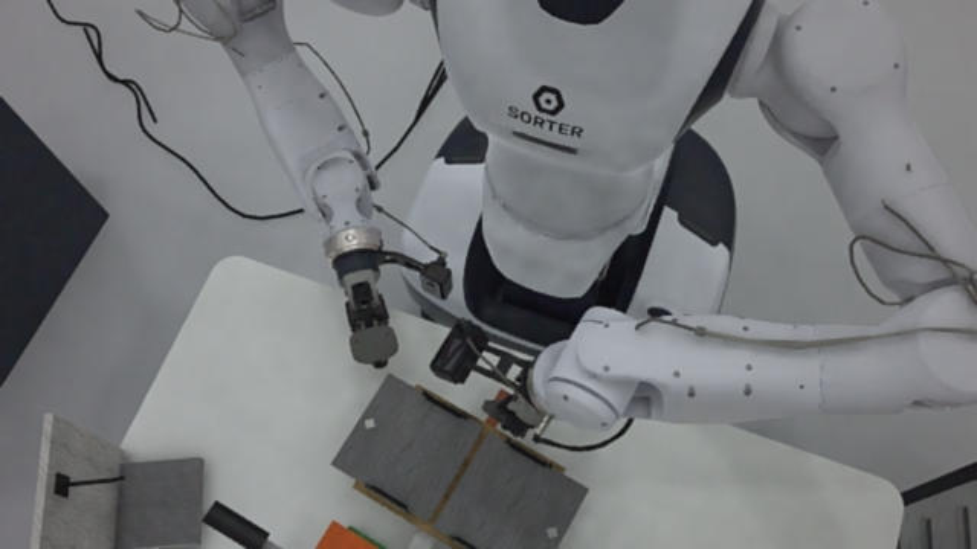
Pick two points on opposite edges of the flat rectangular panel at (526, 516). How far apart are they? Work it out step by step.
True size ≈ 14.1 cm
Endpoints: (461, 479), (562, 538)
Size in the image = √((562 − 461)² + (538 − 479)²) = 117 px
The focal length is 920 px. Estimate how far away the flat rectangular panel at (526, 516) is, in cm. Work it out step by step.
Distance = focal length × true size ÷ size in the image = 920 × 14.1 ÷ 117 = 110.9 cm
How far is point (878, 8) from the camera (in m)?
0.847
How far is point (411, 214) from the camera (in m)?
1.747
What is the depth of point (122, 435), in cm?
194.4
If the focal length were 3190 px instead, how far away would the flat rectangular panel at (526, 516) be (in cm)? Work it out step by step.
Distance = focal length × true size ÷ size in the image = 3190 × 14.1 ÷ 117 = 384.4 cm
